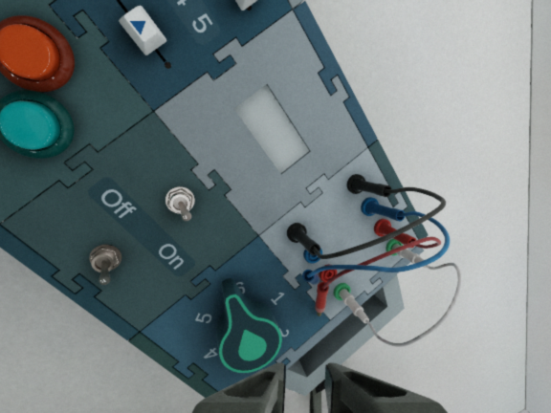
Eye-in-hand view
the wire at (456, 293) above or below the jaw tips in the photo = Above
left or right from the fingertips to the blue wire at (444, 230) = Right
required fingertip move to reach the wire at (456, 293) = Right 82 mm, then up 34 mm, then forward 19 mm
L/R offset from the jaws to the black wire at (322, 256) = Right 11 mm
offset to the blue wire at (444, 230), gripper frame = Right 73 mm, then up 68 mm, then forward 14 mm
